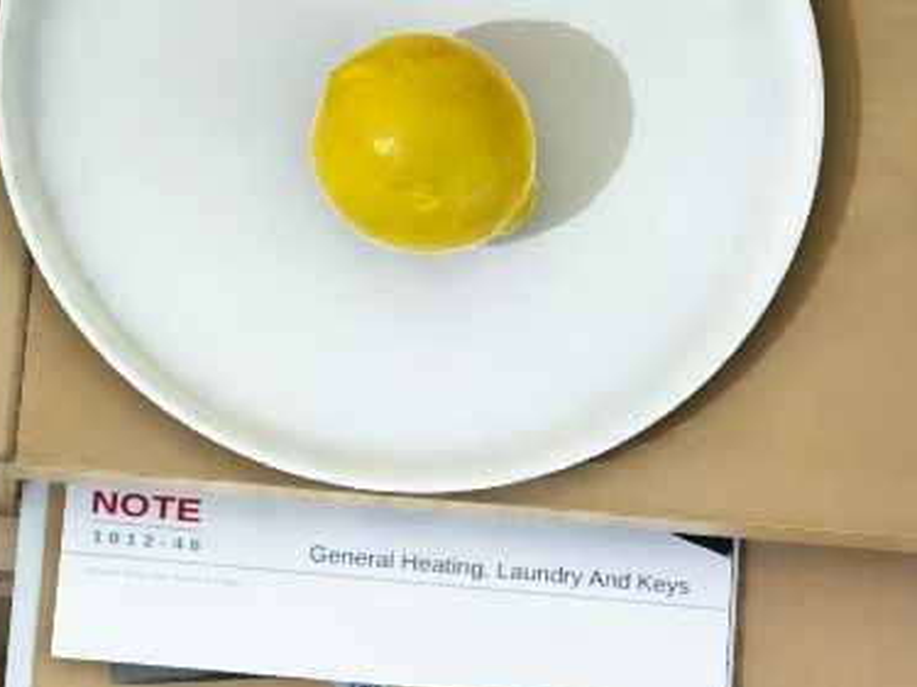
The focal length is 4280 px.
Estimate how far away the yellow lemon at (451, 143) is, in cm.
131.8
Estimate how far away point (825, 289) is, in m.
1.372
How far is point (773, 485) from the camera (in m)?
1.355
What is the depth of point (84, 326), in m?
1.323
